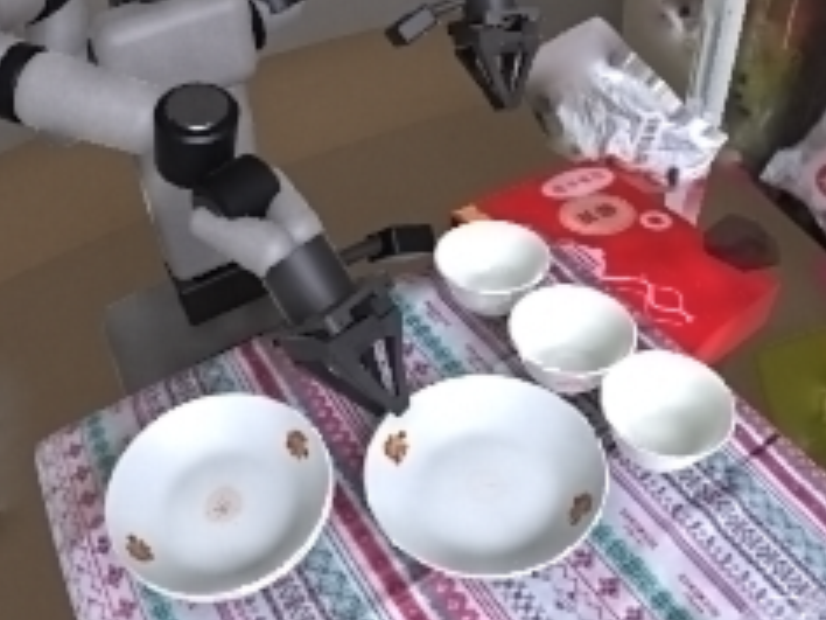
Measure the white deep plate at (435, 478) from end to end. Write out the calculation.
Real size ≈ 17.8 cm
Edge pixels: (364, 476), (609, 476)
Size in pixels = 609 - 364 = 245 px
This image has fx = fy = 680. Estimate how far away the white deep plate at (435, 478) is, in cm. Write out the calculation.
Depth = focal length × real size / size in pixels = 680 × 17.8 / 245 = 49.4 cm
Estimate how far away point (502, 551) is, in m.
0.470
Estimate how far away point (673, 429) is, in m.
0.547
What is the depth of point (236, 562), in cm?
45.1
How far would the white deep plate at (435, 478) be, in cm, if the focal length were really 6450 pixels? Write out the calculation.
Depth = focal length × real size / size in pixels = 6450 × 17.8 / 245 = 468.6 cm
